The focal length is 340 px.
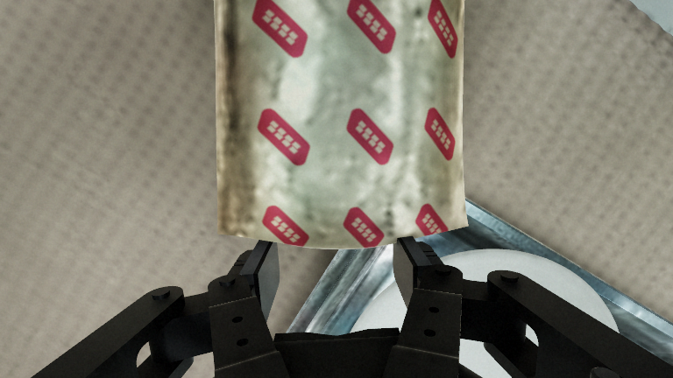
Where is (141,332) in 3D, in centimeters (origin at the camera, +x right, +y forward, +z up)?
(-5.0, 8.7, -3.7)

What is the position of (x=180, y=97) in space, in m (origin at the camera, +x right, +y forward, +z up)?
(-0.093, 0.204, 0.054)

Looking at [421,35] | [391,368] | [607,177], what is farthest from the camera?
[607,177]

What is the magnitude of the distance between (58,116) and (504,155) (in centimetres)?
27.1

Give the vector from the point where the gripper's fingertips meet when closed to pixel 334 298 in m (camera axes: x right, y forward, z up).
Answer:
(-0.001, 0.063, -0.038)

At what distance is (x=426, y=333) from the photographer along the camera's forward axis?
0.07m

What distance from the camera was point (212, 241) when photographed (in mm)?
220

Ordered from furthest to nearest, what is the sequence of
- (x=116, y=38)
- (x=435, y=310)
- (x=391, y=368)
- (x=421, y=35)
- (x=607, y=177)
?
(x=607, y=177) > (x=116, y=38) > (x=421, y=35) > (x=435, y=310) > (x=391, y=368)

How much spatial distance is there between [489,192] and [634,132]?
3.77 inches

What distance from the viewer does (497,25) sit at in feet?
0.66

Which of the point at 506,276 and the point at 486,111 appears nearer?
the point at 506,276

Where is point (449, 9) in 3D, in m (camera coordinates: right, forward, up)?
(0.042, 0.128, 0.067)

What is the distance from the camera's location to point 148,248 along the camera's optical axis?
22.0cm

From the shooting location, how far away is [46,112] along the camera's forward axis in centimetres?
20.4

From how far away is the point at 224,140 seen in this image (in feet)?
0.46

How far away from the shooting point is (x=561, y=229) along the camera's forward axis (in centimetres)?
22.4

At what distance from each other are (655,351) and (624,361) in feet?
0.80

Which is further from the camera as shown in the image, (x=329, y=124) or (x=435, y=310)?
(x=329, y=124)

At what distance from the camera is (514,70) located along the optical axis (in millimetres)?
205

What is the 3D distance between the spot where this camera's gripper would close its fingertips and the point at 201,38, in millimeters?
148

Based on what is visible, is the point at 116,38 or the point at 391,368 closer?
the point at 391,368

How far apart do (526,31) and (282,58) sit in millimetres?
159

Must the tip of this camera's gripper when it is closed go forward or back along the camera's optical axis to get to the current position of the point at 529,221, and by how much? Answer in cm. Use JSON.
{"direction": "forward", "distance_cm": 7.0}

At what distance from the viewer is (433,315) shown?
79mm

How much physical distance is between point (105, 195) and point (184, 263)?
0.06 metres

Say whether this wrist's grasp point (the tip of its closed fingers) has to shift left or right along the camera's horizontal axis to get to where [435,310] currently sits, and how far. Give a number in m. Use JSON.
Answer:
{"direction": "right", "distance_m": 0.024}

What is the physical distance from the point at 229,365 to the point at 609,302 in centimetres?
24.3
